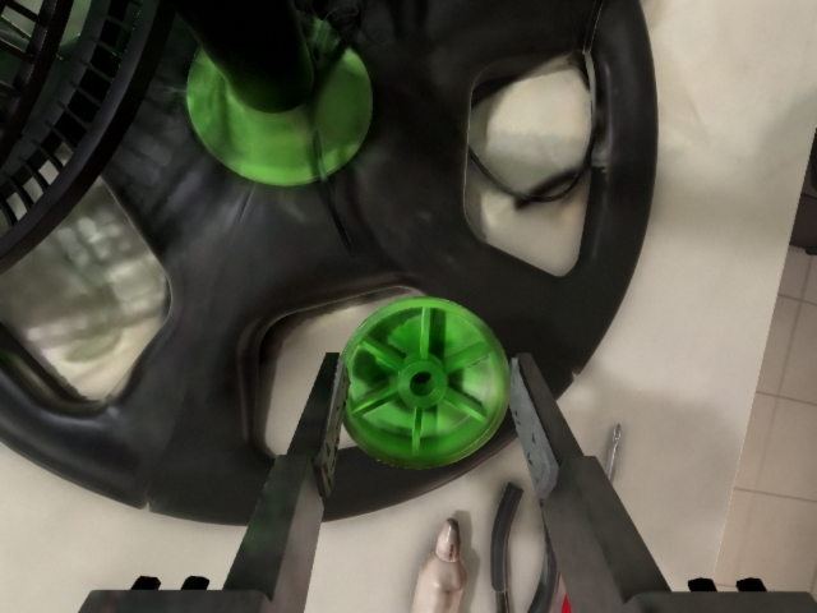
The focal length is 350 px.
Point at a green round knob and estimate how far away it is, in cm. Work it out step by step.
Pixel: (416, 405)
Edges: (422, 296), (429, 468)
Apparent span = sqrt((429 - 422)^2 + (468 - 296)^2) = 172 px
True span: about 5.8 cm
Distance = focal length * true span / apparent span = 350 * 5.8 / 172 = 11.8 cm
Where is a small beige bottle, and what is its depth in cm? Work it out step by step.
Pixel: (443, 586)
Edges: (417, 580), (464, 590)
Apparent span = sqrt((464 - 417)^2 + (590 - 580)^2) = 48 px
True span: about 3.1 cm
Distance = focal length * true span / apparent span = 350 * 3.1 / 48 = 22.6 cm
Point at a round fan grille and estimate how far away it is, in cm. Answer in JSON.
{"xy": [58, 19], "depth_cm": 10.9}
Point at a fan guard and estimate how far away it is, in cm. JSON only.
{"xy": [104, 33], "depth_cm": 16.4}
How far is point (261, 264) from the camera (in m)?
0.192
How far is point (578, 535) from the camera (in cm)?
7.3
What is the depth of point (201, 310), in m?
0.195
